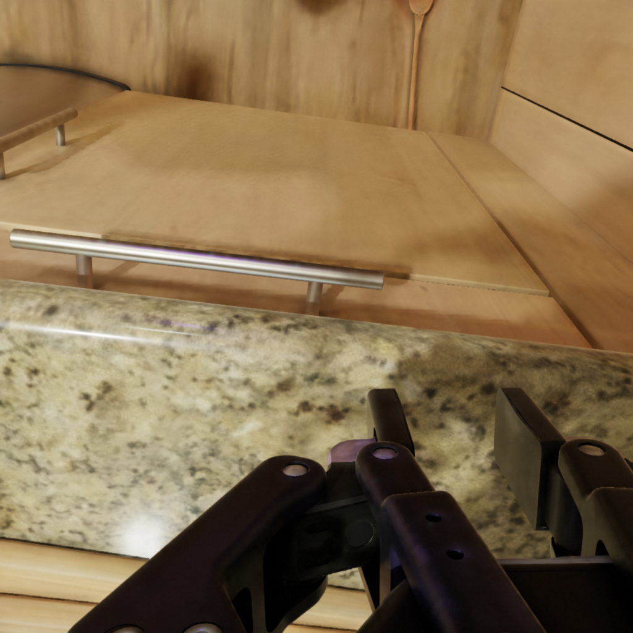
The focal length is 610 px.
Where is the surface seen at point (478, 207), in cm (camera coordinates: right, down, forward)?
(15.9, -10.7, 59.7)

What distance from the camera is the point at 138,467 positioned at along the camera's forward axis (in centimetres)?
29.1

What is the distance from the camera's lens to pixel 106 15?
96.7 centimetres

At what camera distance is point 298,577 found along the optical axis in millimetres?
118

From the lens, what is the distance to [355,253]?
44.2 centimetres

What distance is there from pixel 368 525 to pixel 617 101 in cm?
57.0

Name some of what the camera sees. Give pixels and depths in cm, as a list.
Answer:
- wooden spoon [414, 5]: 95.0 cm

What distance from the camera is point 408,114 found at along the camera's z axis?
3.365 ft

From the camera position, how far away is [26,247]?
32.6 cm

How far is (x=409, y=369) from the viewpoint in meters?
0.266

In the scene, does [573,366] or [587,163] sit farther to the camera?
[587,163]

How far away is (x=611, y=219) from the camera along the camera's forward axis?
54.6 centimetres

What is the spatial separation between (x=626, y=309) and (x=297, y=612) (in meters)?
0.376

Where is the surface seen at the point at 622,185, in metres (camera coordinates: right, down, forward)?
(0.269, -0.116, 0.535)

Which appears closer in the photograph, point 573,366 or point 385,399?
point 385,399

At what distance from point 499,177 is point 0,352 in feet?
2.001

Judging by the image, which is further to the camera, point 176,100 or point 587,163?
point 176,100

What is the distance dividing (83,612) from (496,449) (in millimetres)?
240
